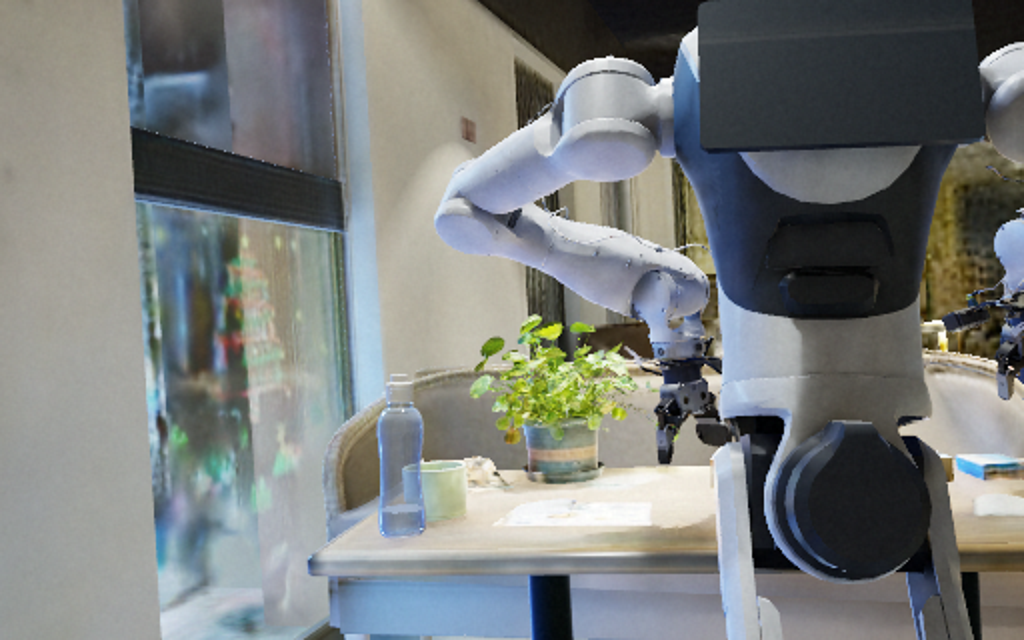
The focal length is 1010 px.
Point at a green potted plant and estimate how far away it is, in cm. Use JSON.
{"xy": [555, 395], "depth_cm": 184.6}
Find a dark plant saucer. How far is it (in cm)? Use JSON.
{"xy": [557, 477], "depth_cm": 182.5}
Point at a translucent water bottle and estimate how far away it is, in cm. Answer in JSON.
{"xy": [397, 511], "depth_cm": 146.0}
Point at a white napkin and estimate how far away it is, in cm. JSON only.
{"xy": [983, 507], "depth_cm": 145.2}
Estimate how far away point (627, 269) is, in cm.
143.2
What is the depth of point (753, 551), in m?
1.071
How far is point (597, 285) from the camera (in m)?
1.454
